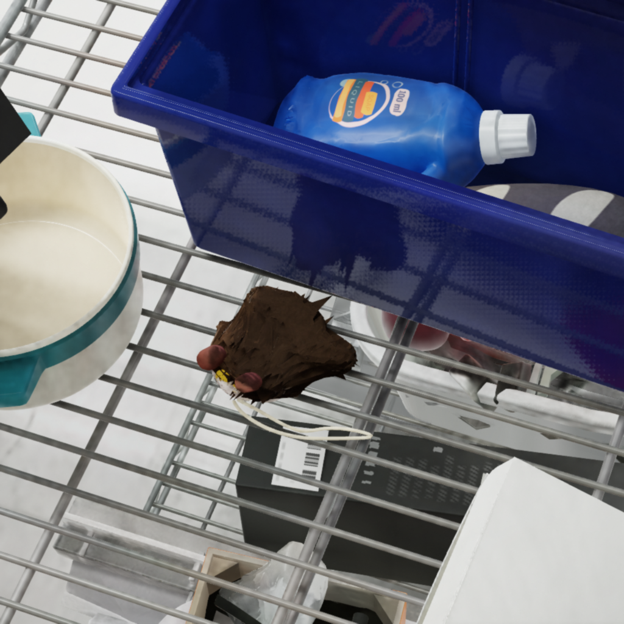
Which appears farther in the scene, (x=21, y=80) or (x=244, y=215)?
(x=21, y=80)

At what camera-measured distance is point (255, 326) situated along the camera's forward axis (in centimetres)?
86.5

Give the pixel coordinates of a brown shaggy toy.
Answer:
[267,342]

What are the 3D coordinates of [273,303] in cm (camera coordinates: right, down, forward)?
(-1.7, -0.4, 87.3)

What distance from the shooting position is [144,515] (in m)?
0.86

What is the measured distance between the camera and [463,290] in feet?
2.80

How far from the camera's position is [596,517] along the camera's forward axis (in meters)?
0.67

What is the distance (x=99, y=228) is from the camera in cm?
93.9

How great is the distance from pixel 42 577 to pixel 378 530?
380mm

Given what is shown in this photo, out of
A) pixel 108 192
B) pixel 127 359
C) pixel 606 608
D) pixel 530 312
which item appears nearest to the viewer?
pixel 606 608

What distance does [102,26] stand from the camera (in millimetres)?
1021

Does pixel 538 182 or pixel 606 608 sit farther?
pixel 538 182

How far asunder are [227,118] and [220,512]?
913 millimetres

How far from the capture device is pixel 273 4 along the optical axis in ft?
3.02

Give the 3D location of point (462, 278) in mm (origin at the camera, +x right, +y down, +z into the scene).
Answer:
(67, -15, 845)

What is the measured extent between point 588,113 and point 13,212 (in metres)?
0.29

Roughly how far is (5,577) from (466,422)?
44.1cm

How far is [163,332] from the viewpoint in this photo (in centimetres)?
178.7
